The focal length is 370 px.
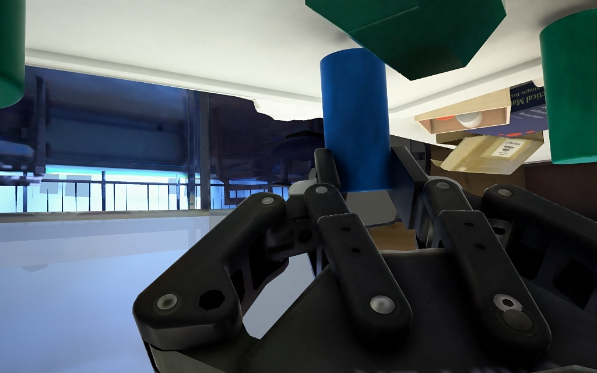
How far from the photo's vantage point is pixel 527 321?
69 millimetres

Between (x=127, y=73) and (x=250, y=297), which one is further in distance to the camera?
(x=127, y=73)

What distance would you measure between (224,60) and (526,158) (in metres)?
0.97

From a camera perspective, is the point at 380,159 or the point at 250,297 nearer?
the point at 250,297

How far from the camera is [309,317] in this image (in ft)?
0.26

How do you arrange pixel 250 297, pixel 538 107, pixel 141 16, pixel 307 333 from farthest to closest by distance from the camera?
1. pixel 538 107
2. pixel 141 16
3. pixel 250 297
4. pixel 307 333

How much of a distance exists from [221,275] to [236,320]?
0.038 feet

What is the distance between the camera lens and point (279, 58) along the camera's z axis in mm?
193

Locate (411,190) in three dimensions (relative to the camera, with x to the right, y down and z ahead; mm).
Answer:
(42, 1, 137)

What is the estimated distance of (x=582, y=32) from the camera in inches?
5.83

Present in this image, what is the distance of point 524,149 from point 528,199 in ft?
3.05

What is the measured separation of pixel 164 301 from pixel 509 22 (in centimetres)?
18.0

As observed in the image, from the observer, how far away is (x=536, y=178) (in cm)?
172.8

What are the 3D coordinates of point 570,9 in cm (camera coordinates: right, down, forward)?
(11.6, -7.6, 15.6)

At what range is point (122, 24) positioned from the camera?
5.99 inches

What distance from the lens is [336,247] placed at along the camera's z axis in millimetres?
90

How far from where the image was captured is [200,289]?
0.277ft
